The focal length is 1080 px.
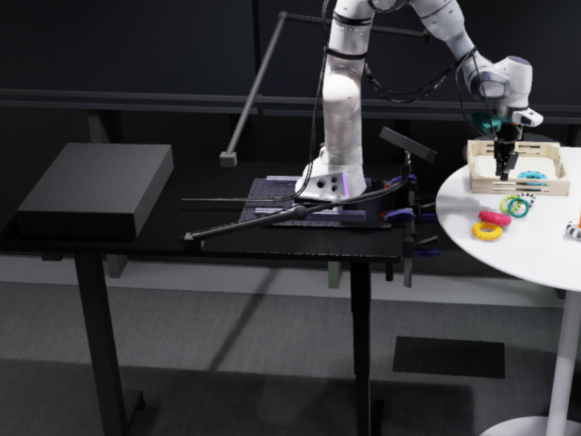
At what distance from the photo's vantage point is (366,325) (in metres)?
3.49

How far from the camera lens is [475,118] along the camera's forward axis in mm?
3109

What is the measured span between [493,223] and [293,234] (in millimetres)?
582

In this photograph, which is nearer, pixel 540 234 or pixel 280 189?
pixel 540 234

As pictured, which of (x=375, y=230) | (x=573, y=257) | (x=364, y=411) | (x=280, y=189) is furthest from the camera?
(x=364, y=411)

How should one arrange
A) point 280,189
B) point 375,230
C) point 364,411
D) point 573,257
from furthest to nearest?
point 364,411, point 280,189, point 375,230, point 573,257

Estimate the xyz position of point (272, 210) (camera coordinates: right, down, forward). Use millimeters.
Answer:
(-55, -23, 3242)

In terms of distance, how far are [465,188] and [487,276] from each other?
1.55m

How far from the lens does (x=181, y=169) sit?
3611 millimetres

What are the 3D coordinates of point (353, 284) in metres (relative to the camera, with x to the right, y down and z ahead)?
(0.201, 0.211, 3.415)

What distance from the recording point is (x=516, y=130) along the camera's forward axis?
3.09 meters

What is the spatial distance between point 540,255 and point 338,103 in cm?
71.0

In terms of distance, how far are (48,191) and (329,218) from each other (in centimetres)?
85.9

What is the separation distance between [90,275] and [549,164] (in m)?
1.54

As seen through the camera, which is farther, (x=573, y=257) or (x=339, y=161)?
(x=339, y=161)

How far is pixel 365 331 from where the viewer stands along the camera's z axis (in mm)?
3500

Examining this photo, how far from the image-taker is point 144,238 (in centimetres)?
320.3

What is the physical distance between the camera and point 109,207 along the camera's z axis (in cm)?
319.5

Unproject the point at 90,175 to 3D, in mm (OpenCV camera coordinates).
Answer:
(-623, -132, 3392)

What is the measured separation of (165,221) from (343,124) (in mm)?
625

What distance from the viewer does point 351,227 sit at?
318.1cm

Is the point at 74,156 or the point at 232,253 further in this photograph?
the point at 74,156

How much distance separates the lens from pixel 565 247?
3.03m
